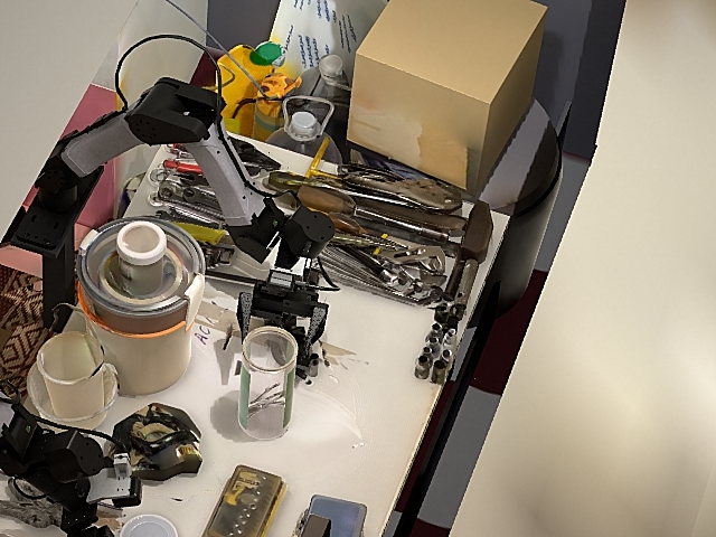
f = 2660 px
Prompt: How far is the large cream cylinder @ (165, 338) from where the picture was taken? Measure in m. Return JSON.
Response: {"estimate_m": 4.09}

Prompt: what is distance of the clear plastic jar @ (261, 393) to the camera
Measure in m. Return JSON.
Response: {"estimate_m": 4.07}

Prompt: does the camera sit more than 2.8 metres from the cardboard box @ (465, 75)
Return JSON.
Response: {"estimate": true}

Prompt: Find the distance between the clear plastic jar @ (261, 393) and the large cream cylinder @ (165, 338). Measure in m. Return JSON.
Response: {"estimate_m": 0.17}

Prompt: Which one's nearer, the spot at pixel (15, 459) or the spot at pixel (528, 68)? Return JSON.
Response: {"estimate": "spot at pixel (15, 459)"}

